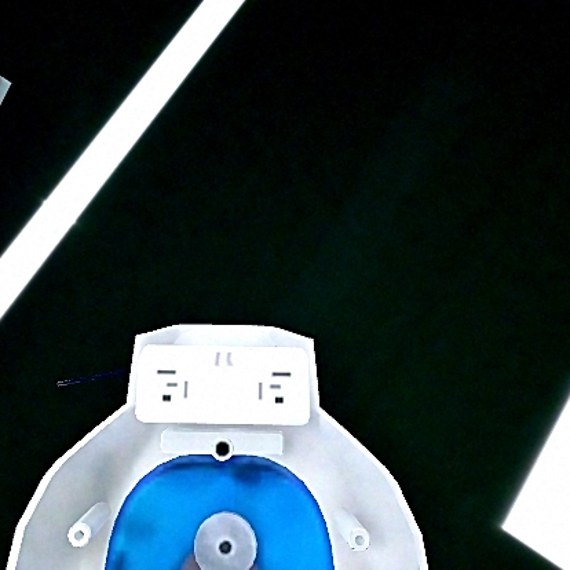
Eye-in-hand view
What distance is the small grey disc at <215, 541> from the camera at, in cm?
I'd estimate 9.9 centimeters.
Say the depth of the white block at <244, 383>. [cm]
9.2 centimeters, roughly.
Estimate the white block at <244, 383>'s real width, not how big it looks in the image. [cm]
1.8 centimeters or so.
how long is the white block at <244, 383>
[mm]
It comes to about 41 millimeters.
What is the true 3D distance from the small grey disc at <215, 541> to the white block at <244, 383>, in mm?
It's about 42 millimeters.
